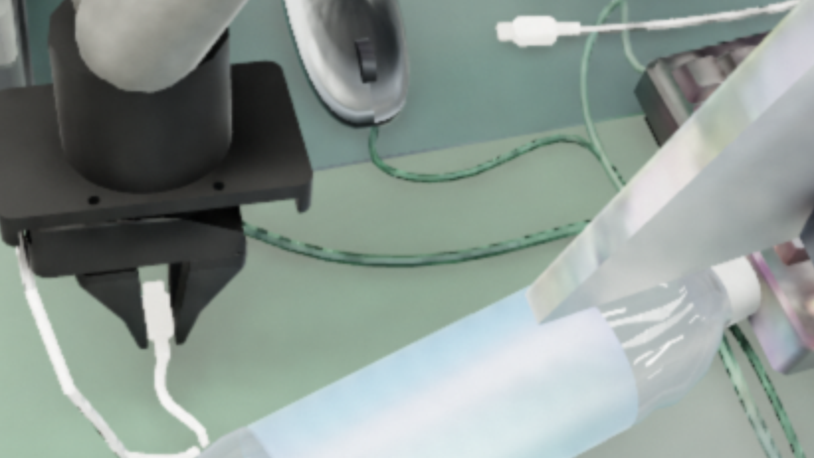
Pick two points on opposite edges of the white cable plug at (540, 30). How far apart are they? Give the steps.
Actual span ≈ 3.6 cm
Endpoints: (497, 30), (579, 30)
Span in pixels = 579 − 497 = 82 px
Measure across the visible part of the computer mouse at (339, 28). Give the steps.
Actual span ≈ 4.8 cm
Endpoints: (293, 42), (401, 10)
Span in pixels = √((401 − 293)² + (42 − 10)²) = 113 px
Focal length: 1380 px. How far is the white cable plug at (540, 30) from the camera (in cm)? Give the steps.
Distance = focal length × actual span ÷ span in pixels = 1380 × 3.6 ÷ 82 = 60.6 cm
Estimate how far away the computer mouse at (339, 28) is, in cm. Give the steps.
Distance = focal length × actual span ÷ span in pixels = 1380 × 4.8 ÷ 113 = 58.6 cm
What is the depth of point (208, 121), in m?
0.430
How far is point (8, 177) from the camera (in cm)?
44.5
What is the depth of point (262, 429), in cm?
46.6
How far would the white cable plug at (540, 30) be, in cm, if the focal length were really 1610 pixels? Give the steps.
Distance = focal length × actual span ÷ span in pixels = 1610 × 3.6 ÷ 82 = 70.7 cm
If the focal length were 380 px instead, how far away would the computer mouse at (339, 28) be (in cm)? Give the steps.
Distance = focal length × actual span ÷ span in pixels = 380 × 4.8 ÷ 113 = 16.1 cm
